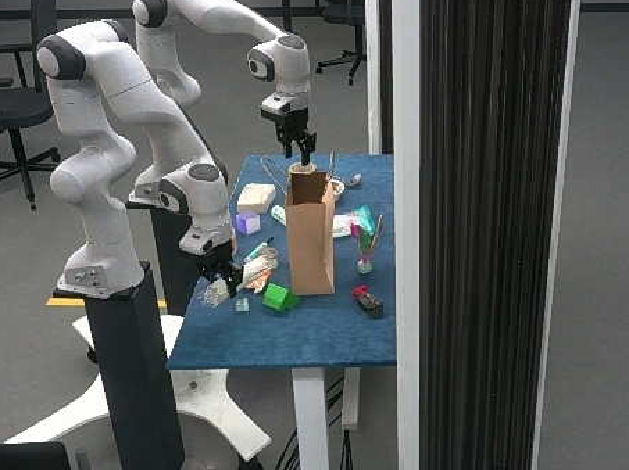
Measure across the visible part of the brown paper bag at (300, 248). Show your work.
Real size ≈ 33.1 cm
Endpoints: (297, 173), (303, 295)
Size in the image = √((303 - 297)² + (295 - 173)²) = 122 px
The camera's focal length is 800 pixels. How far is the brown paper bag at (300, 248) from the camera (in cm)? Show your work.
Distance from the camera = focal length · real size / size in the image = 800 · 33.1 / 122 = 217.0 cm
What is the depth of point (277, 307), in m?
2.030
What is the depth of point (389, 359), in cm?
187.7
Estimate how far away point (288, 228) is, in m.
2.024
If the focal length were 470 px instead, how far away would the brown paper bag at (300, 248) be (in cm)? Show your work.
Distance from the camera = focal length · real size / size in the image = 470 · 33.1 / 122 = 127.5 cm
